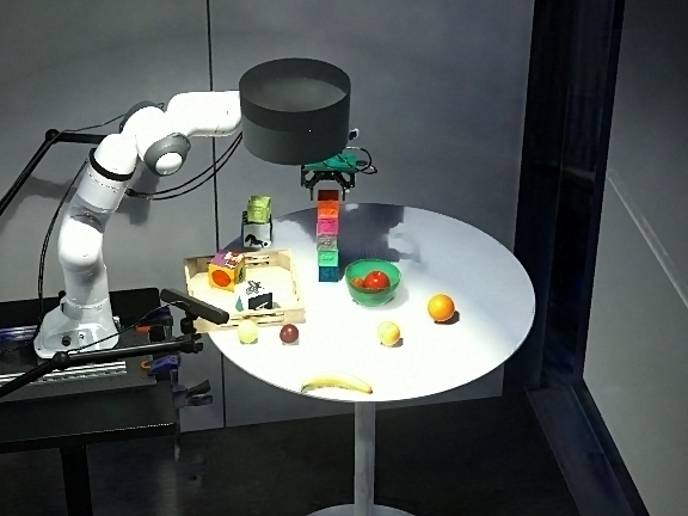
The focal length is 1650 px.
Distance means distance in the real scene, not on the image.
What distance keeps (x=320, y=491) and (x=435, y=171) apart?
3.675ft

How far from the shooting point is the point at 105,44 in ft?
15.689

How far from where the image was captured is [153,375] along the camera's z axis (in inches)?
169.60

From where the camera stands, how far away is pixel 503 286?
455.1cm

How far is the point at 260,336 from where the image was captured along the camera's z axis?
435.7 centimetres

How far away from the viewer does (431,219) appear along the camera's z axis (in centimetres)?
482.7

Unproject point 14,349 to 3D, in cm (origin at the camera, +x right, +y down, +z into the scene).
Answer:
(-87.0, 24.2, 433.3)

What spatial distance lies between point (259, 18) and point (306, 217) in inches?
23.68

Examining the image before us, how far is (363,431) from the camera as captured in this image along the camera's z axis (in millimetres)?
4757

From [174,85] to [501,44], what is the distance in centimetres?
100.0

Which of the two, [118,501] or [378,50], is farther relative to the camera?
[118,501]

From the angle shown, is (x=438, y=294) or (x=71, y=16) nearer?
(x=438, y=294)

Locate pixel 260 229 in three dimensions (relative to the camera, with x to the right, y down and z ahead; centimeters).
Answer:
(-23.5, -8.0, 466.2)

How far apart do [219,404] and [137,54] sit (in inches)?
53.87

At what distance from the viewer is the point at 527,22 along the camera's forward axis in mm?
5000

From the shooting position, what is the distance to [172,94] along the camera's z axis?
16.125 ft

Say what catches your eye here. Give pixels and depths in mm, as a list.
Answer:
- yellow banana (354,384): 4155 mm
- green bowl (379,265): 4521 mm
- patterned block (263,239): 4679 mm

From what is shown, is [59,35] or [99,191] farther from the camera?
[59,35]
